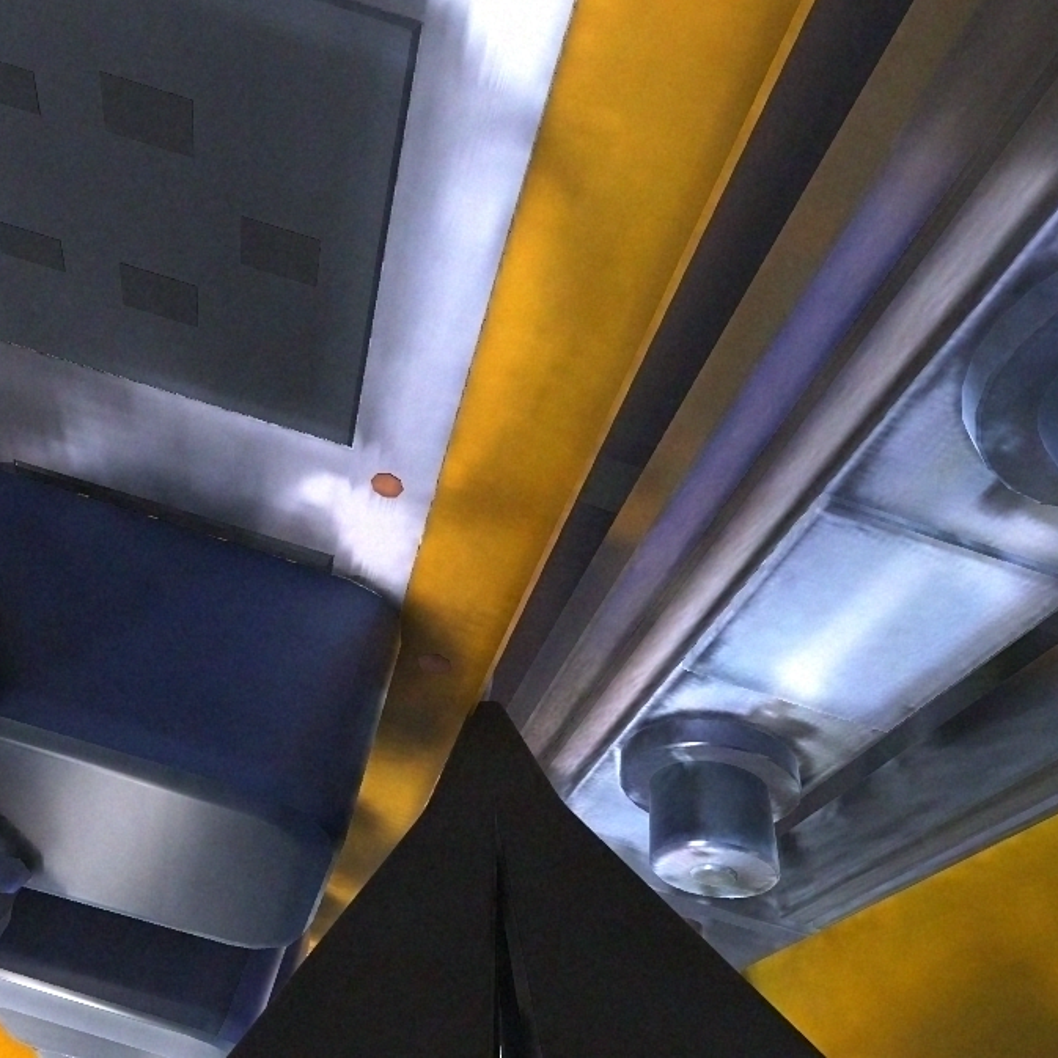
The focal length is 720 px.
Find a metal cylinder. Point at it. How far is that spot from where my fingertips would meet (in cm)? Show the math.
Where the fingertips would meet: pixel (486, 732), depth ≈ 11.5 cm
Metal cylinder: pixel (709, 838), depth ≈ 30.6 cm
Forward = object depth − fingertip depth = 30.6 − 11.5 = 19.1 cm
Right of the fingertips ≈ 9.8 cm
Down from the fingertips ≈ 12.0 cm
Total distance = √(forward² + right² + down²) = √(19.1² + 9.8² + 12.0²) = 24.6 cm
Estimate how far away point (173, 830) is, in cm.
6.9
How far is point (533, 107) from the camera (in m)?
0.050
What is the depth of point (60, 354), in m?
0.072
